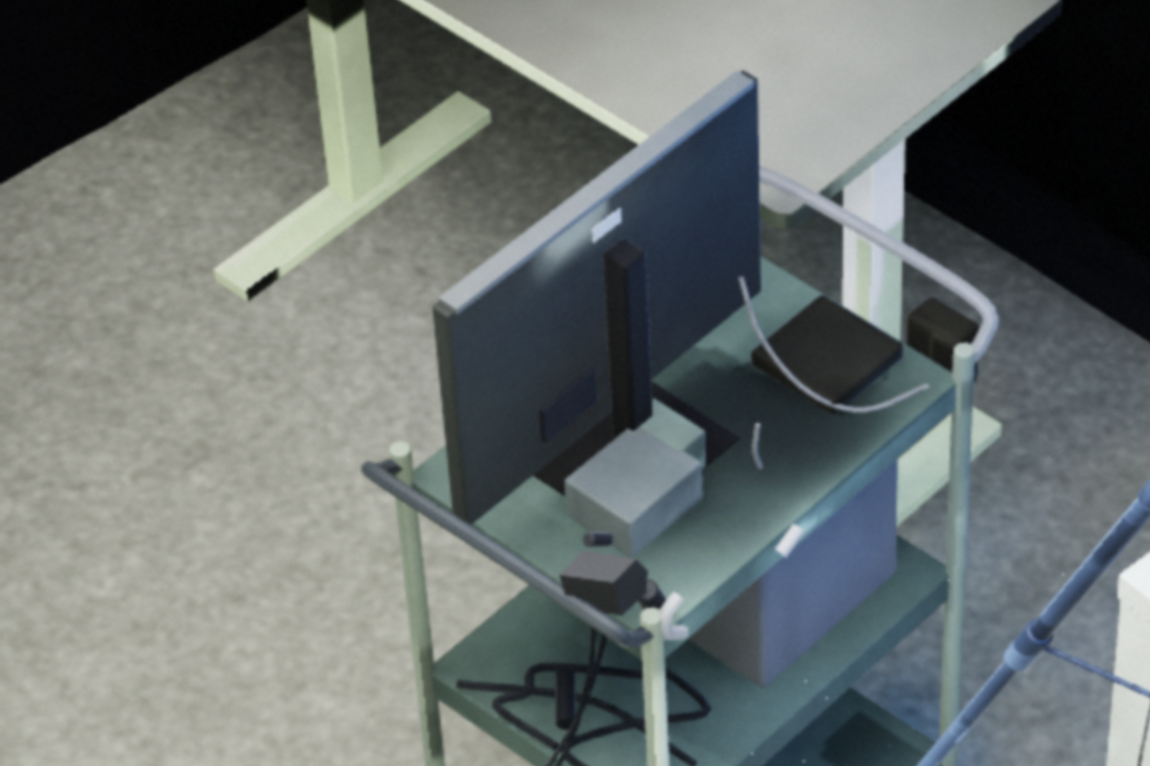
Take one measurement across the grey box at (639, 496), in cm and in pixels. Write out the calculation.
Real span ≈ 11.6 cm
Opposite edges: (600, 449), (667, 529)
Apparent span = √((667 − 600)² + (529 − 449)²) = 104 px
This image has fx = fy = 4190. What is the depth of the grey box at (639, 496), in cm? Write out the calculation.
Depth = focal length × real span / apparent span = 4190 × 11.6 / 104 = 467.3 cm
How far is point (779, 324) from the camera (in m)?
4.910
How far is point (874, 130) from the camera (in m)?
5.137
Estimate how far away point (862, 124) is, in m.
5.143
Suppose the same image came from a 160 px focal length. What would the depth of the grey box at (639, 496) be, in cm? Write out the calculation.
Depth = focal length × real span / apparent span = 160 × 11.6 / 104 = 17.8 cm
